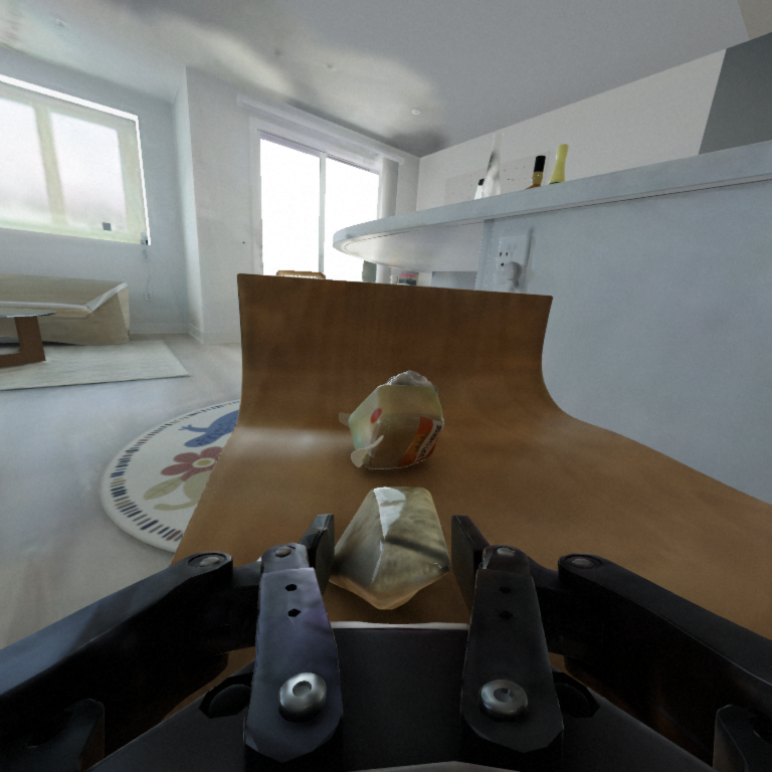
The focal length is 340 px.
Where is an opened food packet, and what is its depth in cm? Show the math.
Pixel: (405, 439)
Endpoints: (351, 436), (441, 408)
Apparent size = sqrt((441 - 351)**2 + (436 - 408)**2) = 94 px
Real size ~ 6.5 cm
Depth = focal length * real size / apparent size = 340 * 6.5 / 94 = 23.5 cm
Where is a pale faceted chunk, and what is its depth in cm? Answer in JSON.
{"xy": [367, 557], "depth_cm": 11.2}
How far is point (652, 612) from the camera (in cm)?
6.8
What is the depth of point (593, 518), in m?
0.202
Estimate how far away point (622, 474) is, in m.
0.251
